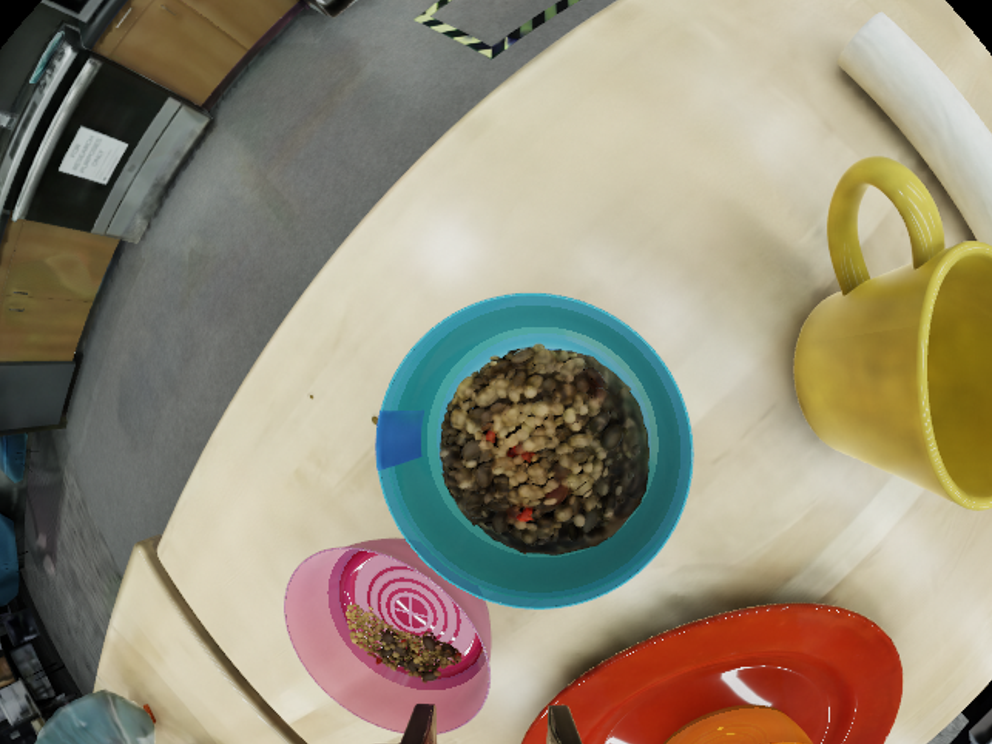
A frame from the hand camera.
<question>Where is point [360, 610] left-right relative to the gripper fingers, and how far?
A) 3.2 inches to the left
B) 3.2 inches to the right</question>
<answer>A</answer>
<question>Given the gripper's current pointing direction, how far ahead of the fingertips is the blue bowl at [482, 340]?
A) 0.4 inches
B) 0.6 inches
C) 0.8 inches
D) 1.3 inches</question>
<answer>D</answer>
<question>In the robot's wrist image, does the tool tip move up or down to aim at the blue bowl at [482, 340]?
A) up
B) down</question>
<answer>A</answer>
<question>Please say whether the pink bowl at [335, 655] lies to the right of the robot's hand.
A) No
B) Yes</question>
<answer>A</answer>
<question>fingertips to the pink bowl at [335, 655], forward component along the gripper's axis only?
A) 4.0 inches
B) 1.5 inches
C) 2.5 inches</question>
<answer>A</answer>
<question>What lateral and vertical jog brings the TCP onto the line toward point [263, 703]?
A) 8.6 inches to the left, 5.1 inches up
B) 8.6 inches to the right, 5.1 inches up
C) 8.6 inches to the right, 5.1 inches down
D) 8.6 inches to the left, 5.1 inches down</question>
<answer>D</answer>
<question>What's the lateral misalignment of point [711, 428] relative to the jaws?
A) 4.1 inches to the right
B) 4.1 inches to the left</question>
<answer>A</answer>
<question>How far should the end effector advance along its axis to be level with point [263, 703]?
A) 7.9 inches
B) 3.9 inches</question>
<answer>A</answer>
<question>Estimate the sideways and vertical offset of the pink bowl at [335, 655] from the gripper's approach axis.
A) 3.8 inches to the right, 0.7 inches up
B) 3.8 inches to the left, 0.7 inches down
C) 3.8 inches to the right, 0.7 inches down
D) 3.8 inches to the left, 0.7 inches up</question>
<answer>B</answer>
